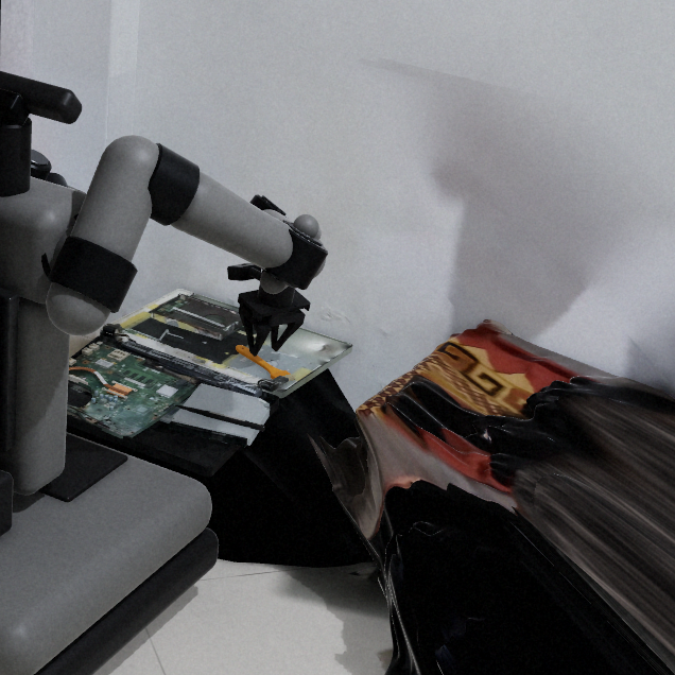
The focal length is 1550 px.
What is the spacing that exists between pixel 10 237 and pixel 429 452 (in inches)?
25.57

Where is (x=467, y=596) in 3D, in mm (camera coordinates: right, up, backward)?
(172, -343, -2056)

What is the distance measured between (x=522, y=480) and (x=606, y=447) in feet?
0.621

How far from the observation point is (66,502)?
6.993 feet

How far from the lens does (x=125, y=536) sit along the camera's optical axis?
81.68 inches

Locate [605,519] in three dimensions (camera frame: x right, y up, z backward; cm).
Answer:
(37.4, -25.4, -216.6)

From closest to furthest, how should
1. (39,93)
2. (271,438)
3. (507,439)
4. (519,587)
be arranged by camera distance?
(39,93) < (519,587) < (507,439) < (271,438)

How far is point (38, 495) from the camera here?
7.024 ft

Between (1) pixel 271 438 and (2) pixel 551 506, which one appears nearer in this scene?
(2) pixel 551 506

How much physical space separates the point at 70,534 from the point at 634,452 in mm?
829

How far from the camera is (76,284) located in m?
1.872

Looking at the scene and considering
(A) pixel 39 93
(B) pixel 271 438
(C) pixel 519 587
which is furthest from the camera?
(B) pixel 271 438

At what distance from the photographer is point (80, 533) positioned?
2067mm

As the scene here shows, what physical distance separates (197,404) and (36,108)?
620 millimetres

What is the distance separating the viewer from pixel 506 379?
239.7 centimetres

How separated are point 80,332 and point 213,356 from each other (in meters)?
0.655

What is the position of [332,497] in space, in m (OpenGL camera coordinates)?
(-0.007, -0.250, -2.435)

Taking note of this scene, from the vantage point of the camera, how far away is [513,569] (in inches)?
81.37

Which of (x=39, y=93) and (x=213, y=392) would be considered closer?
(x=39, y=93)

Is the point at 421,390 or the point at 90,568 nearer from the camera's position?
the point at 90,568

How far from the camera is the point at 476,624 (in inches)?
79.97

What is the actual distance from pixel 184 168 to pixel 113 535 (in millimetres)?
506

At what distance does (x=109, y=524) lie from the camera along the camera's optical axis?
2.093 metres
